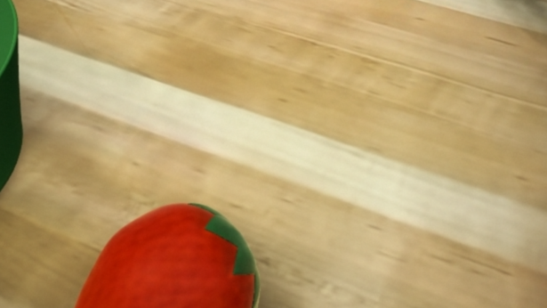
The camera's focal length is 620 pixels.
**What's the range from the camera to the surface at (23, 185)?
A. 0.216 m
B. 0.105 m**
A

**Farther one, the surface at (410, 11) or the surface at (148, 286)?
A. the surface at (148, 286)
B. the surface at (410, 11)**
B

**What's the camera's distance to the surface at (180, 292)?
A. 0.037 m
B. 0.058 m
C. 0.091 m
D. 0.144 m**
D

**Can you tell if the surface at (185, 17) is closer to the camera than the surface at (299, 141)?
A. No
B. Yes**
A

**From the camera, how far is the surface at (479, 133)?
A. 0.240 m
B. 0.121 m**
A

